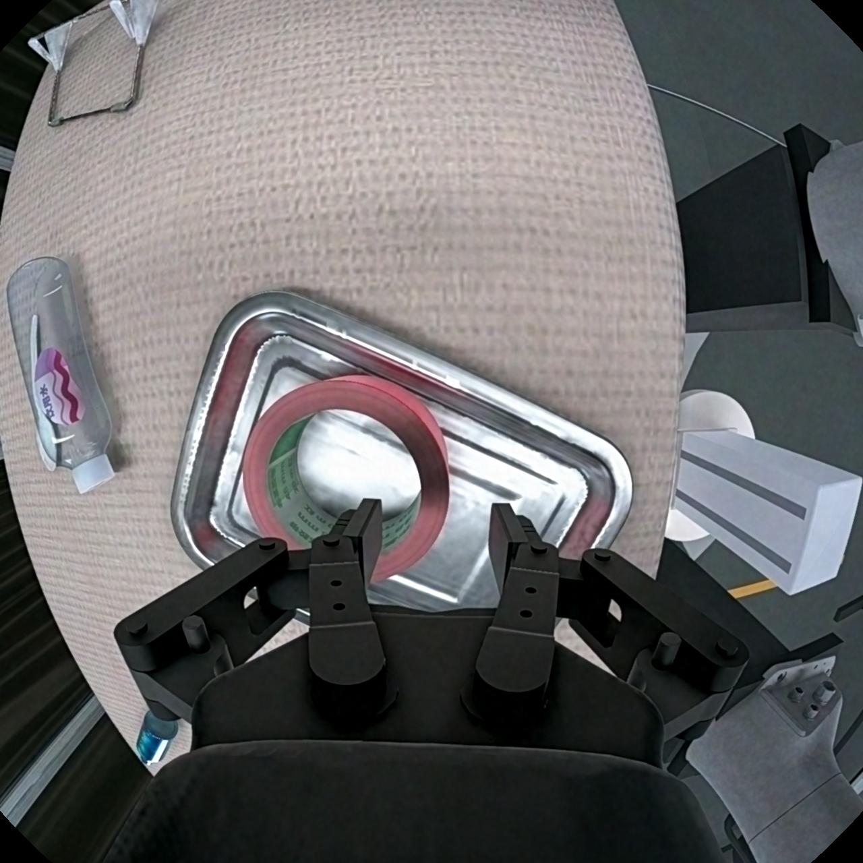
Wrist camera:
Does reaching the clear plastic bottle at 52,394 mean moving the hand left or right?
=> left
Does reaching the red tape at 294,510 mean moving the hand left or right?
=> left
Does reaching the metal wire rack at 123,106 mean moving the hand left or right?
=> left
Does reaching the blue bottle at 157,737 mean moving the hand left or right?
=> left
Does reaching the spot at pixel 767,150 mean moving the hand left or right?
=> right
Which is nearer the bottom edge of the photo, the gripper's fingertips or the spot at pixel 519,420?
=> the gripper's fingertips
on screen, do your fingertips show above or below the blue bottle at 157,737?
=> above
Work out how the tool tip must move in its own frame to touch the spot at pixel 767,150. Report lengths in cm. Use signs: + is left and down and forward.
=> (-28.2, -26.5, 9.6)
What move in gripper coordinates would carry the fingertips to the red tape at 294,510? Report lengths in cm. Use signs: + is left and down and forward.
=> (7.7, 1.5, 4.9)
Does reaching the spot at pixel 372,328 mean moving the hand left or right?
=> left
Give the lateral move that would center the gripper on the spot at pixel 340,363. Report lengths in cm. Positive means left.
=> 5.4
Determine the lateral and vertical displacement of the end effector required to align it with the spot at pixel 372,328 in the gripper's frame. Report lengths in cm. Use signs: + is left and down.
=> (3.3, -8.0)
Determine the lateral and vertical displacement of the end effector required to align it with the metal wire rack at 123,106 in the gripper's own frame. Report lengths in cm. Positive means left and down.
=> (25.3, -29.1)
